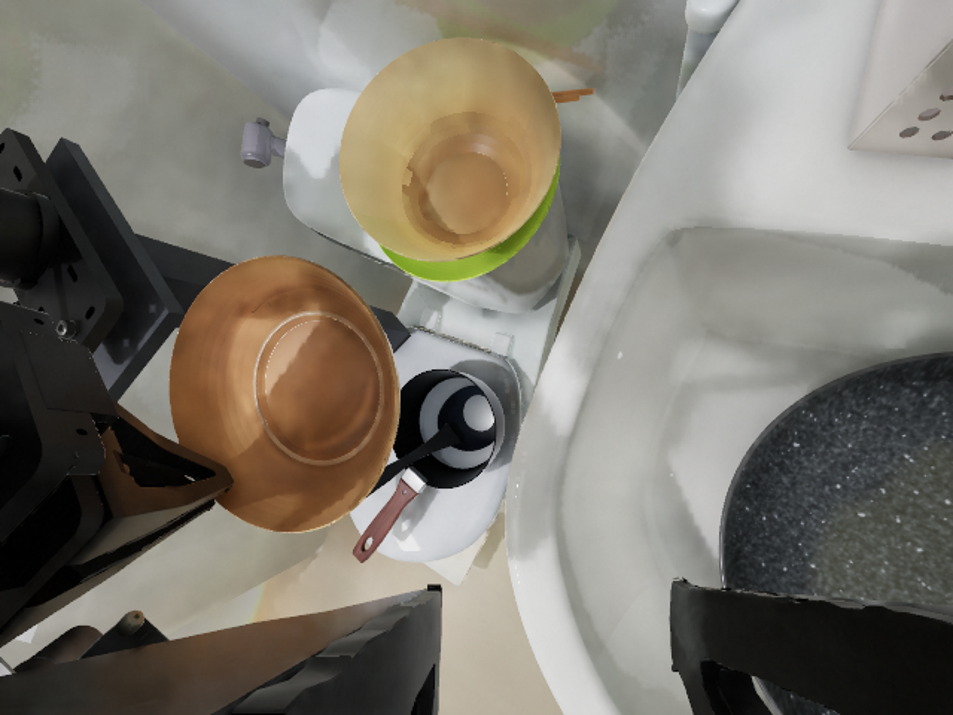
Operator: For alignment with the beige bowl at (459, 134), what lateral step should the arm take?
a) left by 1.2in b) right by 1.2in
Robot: a
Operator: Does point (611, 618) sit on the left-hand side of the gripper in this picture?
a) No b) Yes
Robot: a
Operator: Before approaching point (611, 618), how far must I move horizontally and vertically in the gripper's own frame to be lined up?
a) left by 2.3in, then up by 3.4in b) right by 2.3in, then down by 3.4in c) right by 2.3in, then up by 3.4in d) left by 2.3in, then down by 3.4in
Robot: b
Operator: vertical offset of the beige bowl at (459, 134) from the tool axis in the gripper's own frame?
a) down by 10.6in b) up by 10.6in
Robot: b
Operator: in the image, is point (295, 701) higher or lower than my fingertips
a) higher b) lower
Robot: b
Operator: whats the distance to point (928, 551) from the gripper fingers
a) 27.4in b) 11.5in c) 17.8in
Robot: b
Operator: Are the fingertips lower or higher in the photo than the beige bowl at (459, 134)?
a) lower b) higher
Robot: a
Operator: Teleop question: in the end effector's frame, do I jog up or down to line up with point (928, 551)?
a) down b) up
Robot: a
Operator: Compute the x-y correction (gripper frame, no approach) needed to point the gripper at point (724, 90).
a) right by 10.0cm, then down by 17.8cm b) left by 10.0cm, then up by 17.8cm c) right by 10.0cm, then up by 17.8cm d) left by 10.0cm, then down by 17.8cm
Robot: c
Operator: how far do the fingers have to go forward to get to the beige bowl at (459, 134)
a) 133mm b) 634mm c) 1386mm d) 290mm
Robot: d
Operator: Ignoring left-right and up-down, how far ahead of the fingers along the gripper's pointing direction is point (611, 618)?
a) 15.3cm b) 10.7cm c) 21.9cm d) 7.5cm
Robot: a
